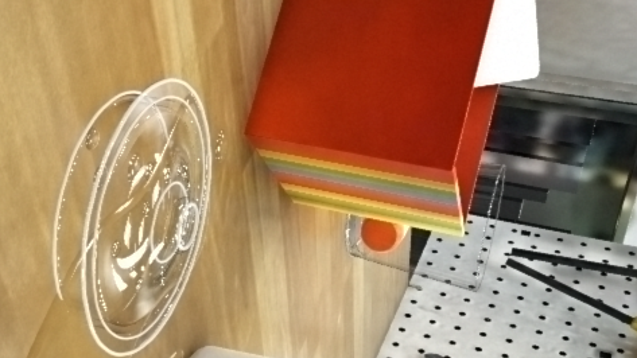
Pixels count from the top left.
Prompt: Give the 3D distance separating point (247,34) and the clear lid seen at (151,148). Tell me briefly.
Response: 12.3 cm or so.

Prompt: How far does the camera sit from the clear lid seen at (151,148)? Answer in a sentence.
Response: The depth is 29.6 cm.

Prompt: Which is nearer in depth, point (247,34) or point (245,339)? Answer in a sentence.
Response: That would be point (247,34).

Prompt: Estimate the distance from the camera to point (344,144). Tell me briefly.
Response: 41.5 cm, roughly.

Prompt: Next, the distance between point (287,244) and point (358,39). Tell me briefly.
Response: Close to 14.7 cm.

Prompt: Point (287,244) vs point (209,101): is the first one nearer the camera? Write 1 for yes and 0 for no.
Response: 0

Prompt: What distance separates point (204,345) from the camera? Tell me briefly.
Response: 42.7 cm.

